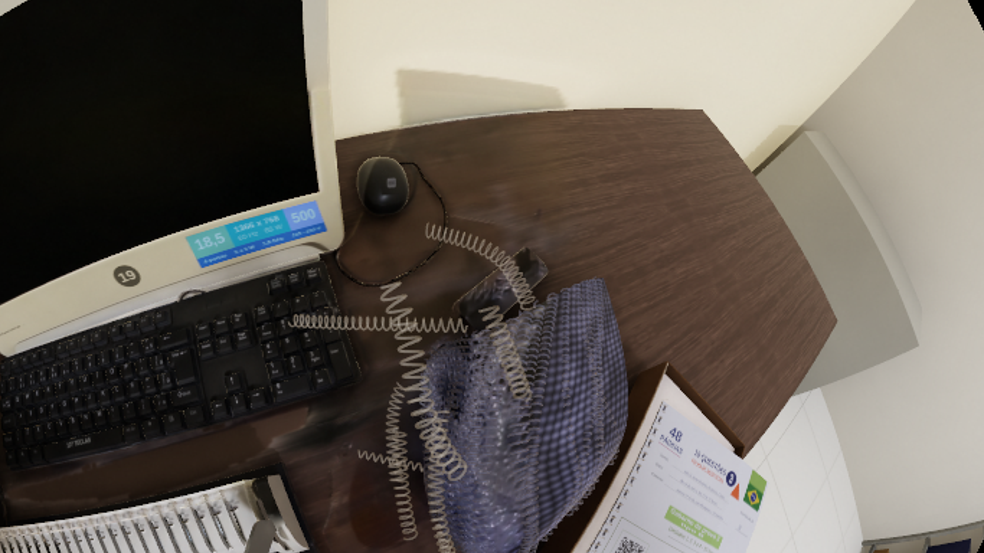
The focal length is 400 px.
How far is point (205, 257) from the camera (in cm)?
31.6
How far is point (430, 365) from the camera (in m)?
0.335
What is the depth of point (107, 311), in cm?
28.5
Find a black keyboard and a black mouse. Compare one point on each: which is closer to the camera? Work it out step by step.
Black keyboard: pixel (136, 373), depth: about 27.5 cm
Black mouse: pixel (385, 189), depth: about 41.9 cm
Comparison: 27.5 < 41.9
Closer: black keyboard
